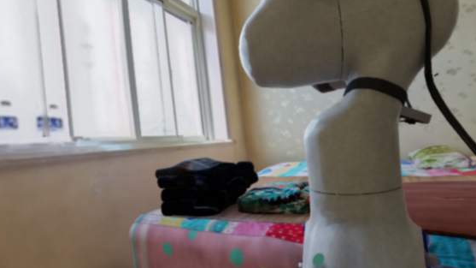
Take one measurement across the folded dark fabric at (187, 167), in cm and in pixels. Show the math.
Physical size: about 26.6 cm
Edges: (155, 172), (227, 162)
Apparent size = sqrt((227 - 155)^2 + (172 - 162)^2) = 73 px
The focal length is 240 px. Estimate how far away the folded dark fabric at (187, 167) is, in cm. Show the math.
Depth = focal length * physical size / apparent size = 240 * 26.6 / 73 = 87.5 cm
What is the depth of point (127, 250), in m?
1.177
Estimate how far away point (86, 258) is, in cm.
101.6
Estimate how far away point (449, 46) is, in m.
1.577
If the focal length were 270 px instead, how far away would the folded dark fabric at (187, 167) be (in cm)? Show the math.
Depth = focal length * physical size / apparent size = 270 * 26.6 / 73 = 98.4 cm
